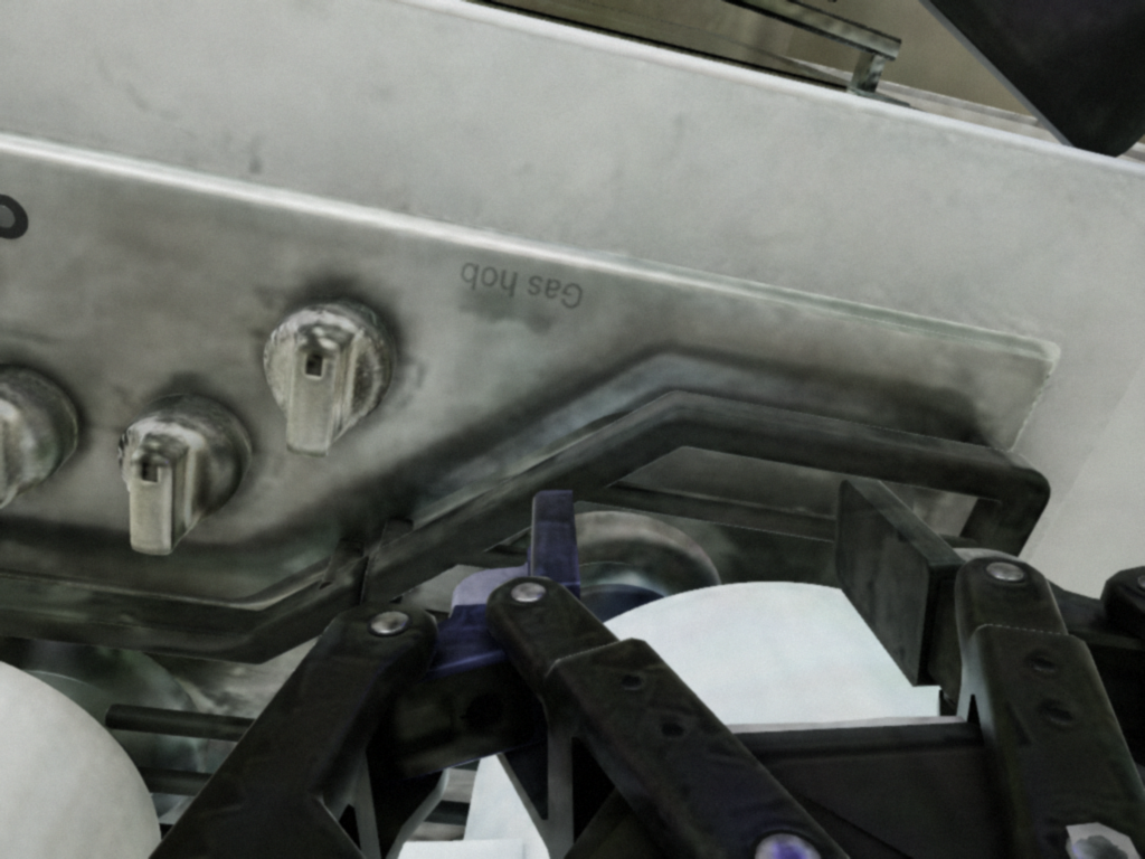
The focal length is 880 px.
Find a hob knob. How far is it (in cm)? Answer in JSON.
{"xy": [333, 379], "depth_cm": 28.0}
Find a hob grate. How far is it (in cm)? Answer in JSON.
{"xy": [890, 458], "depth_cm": 31.2}
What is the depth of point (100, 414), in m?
0.33
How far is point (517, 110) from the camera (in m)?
0.29
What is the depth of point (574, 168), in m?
0.30
